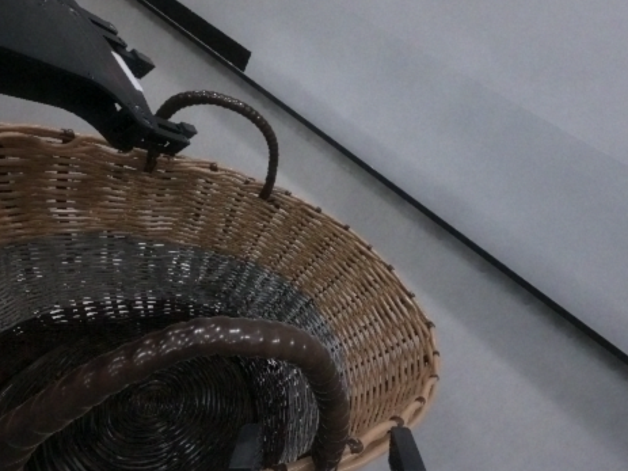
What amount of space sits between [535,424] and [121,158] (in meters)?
0.735

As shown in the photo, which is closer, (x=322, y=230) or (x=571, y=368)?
(x=322, y=230)

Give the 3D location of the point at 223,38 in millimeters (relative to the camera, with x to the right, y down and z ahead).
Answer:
(-210, -457, 660)

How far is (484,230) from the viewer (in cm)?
45.4

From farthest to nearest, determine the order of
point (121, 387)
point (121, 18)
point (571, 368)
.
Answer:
point (121, 18), point (571, 368), point (121, 387)

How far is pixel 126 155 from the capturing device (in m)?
0.275

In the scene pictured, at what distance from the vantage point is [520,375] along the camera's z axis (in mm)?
464

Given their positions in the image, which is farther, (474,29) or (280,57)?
(280,57)

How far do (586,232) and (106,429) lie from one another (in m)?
0.685

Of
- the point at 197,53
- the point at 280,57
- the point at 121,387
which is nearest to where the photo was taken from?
the point at 121,387

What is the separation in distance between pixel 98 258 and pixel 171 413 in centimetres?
21.8

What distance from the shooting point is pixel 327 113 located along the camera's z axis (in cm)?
56.3

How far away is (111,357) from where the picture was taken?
74mm

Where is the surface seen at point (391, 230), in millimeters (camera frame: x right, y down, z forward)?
(156, -9, 541)

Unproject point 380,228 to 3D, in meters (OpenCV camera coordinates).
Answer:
(0.137, -0.012, 0.551)

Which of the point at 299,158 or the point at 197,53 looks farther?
the point at 197,53

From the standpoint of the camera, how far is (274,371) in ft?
1.432

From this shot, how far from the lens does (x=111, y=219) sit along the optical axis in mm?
324

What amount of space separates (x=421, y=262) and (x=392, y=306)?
8.83 inches

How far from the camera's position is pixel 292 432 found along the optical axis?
350mm

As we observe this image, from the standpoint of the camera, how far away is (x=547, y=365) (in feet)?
1.454

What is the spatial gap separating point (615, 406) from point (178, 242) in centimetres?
70.8

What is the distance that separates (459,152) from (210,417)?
21.73 inches
